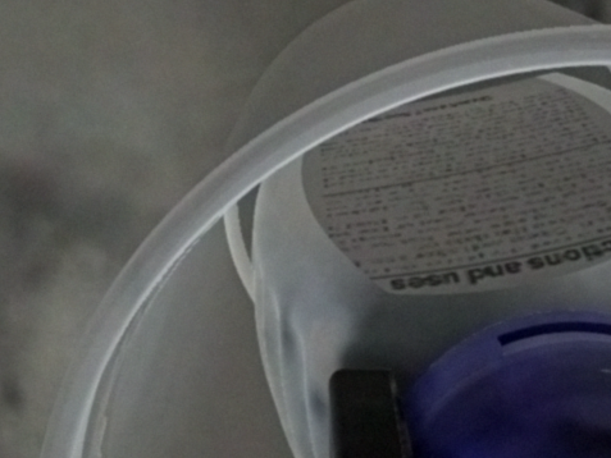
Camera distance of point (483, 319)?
16.3 centimeters

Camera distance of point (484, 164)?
21.5 centimeters

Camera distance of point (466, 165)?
21.7 centimeters

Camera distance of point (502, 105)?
24.8 centimeters

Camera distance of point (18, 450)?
29.9 centimeters

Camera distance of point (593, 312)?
15.4 centimeters

